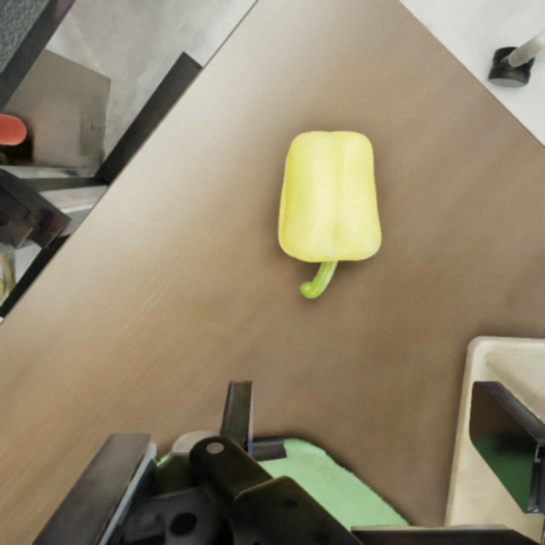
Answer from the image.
Which has the larger depth value, the yellow bell pepper at (316, 216) or the grey chair at (501, 73)?
Answer:
the grey chair
Kindly provide the distance between the spot at pixel (406, 389) and the spot at pixel (277, 358). [millimetres]
Answer:
74 millimeters
Of the spot at pixel (479, 26) and the spot at pixel (441, 200), which has the smaller depth?
Answer:
the spot at pixel (441, 200)
Work out how far the spot at pixel (192, 105) is from the camera's viewpoint. [millimetres]
Answer:
240 millimeters
In this picture, how far from the camera is the spot at pixel (60, 421) in millimetres?
Answer:
274 millimeters
How far off is the spot at pixel (406, 389) from whoever took this picture in millimetres?
Answer:
271 millimeters
From where this photo was taken, how far away is the spot at pixel (277, 358) in millimetres?
Answer:
267 millimeters
What's the distance from my viewpoint to the spot at pixel (5, 480) in millimetres?
Answer:
281 millimeters
